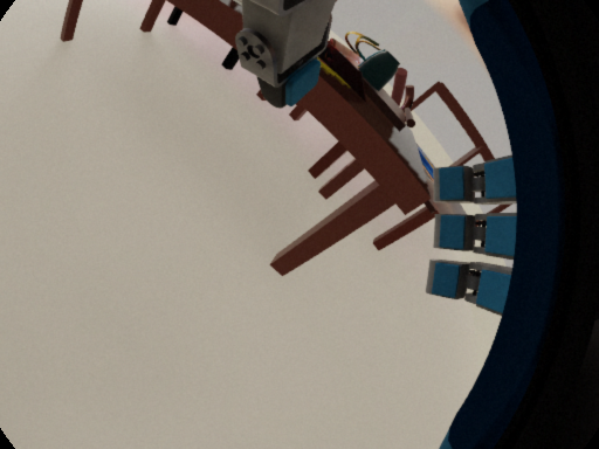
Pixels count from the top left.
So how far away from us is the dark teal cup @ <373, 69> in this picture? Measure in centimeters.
47.7 cm
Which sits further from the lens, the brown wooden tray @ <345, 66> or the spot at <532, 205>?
The brown wooden tray @ <345, 66>
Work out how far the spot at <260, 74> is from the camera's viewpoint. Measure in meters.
0.084 m
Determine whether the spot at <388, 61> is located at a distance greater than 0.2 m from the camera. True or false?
True
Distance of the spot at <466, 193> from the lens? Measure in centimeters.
13.9 cm
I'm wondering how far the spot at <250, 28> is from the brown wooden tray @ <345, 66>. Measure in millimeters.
462 mm
